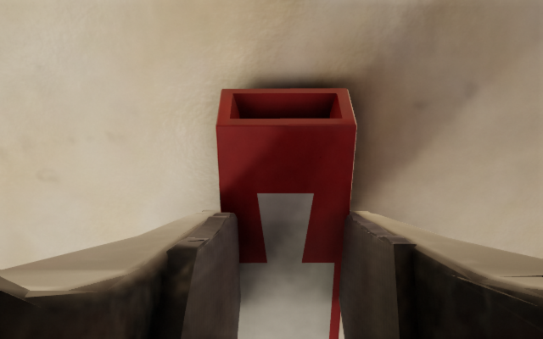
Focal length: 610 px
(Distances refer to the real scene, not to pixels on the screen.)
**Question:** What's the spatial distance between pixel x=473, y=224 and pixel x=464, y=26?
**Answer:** approx 1.7 inches

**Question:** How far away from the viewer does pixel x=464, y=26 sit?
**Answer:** Looks like 3.9 inches.

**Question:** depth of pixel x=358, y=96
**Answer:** I'd say 4.2 inches.

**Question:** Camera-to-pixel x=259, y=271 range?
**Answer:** 4.1 inches from the camera.

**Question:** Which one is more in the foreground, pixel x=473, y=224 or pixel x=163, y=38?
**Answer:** Pixel x=163, y=38, it seems.

